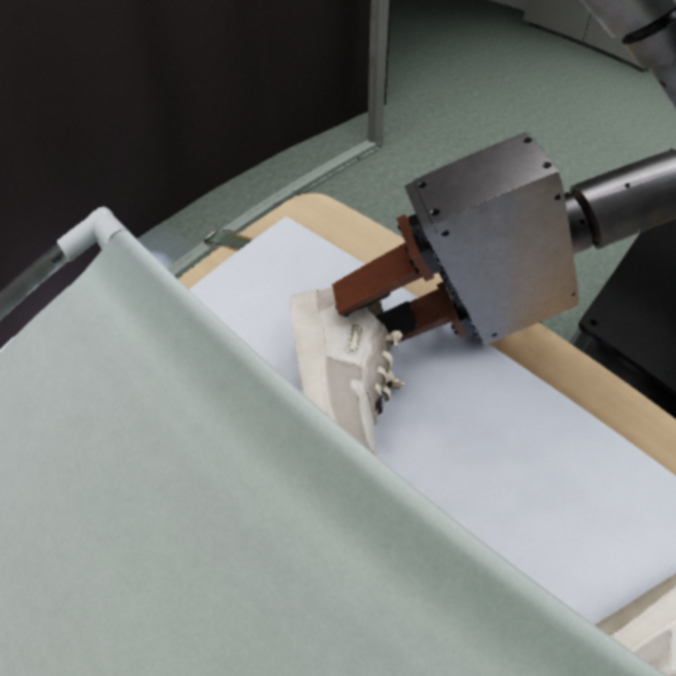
* **the spot at x=642, y=305 depth:** 24.8 in.
* **the spot at x=538, y=326 observed depth:** 16.1 in.
* **depth at the spot at x=485, y=586:** 4.1 in.
* **range offset the spot at x=313, y=347 behind the spot at x=248, y=517:** 7.2 in.
* **which farther the spot at x=394, y=494 or the spot at x=434, y=374:** The spot at x=434, y=374.
* **the spot at x=538, y=326 to the spot at x=434, y=374 straight line:** 4.9 in.
* **Euclidean distance the spot at x=642, y=305 to the spot at x=394, y=494:** 27.3 in.
